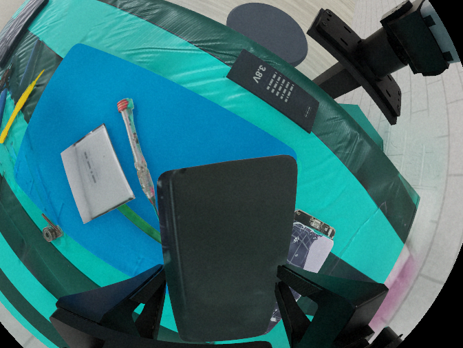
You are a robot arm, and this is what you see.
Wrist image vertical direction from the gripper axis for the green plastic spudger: Up
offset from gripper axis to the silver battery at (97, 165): 107 mm left; 70 mm up
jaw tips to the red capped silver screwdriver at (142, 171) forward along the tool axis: 46 mm
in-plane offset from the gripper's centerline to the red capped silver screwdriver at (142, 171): 65 mm left; 65 mm up
